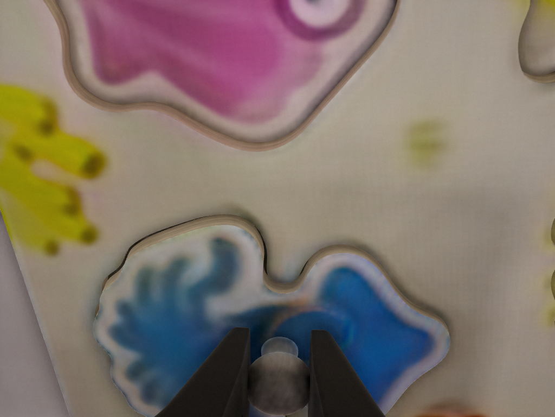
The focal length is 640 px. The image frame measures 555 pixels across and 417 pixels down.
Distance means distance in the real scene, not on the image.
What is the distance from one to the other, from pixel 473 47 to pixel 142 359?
3.12 inches

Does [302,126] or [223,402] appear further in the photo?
[302,126]

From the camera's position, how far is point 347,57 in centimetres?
9.8

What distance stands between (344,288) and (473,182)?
2.8 centimetres

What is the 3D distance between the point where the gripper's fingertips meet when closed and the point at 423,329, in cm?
2.6

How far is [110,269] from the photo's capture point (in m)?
0.115

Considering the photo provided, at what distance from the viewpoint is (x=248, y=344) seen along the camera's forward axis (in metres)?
0.107

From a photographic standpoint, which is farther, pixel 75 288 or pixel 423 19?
pixel 75 288

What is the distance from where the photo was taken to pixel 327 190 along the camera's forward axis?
105 millimetres

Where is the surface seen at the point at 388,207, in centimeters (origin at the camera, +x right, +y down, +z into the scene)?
(1.8, 0.0, 10.6)

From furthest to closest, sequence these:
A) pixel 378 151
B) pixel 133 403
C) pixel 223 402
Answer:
pixel 133 403 → pixel 378 151 → pixel 223 402

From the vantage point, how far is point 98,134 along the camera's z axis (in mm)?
103

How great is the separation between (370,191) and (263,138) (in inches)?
0.77

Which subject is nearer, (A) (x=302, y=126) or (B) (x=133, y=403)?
(A) (x=302, y=126)

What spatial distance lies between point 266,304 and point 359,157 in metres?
0.031

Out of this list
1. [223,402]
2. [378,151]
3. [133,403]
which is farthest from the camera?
[133,403]

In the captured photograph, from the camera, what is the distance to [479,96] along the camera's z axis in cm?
9.6

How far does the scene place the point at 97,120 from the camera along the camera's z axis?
3.99 inches

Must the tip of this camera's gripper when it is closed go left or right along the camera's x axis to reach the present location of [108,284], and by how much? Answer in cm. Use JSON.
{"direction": "left", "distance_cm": 3.0}

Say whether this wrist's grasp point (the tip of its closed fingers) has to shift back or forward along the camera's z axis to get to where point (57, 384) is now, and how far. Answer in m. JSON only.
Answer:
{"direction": "forward", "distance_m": 0.029}

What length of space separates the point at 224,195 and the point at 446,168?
1.43 inches

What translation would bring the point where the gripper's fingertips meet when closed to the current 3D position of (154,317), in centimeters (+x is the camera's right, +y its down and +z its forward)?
(-2.3, -0.7, 0.1)

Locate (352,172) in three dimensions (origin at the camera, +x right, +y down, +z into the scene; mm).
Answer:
(12, -6, 103)

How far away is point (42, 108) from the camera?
0.101 metres

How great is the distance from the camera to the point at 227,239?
10.7 centimetres

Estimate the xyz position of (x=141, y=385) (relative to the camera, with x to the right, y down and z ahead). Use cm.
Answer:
(-2.6, 3.4, 12.3)
